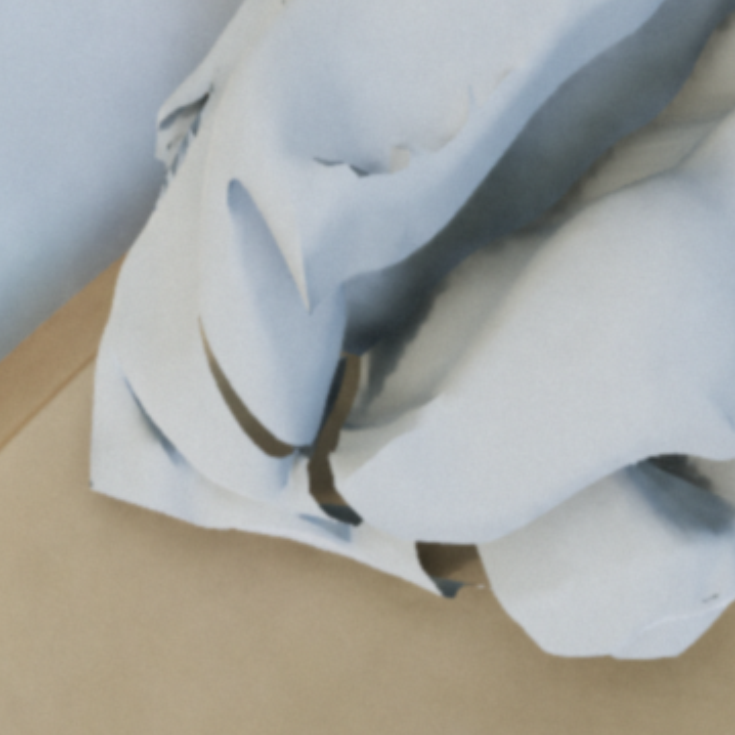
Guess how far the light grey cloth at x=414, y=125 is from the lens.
3.9 centimetres
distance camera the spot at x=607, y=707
10.5 centimetres
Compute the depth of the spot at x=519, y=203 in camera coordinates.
6.9 centimetres
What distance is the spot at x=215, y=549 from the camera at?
15.1 centimetres
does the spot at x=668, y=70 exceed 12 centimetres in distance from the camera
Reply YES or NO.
NO
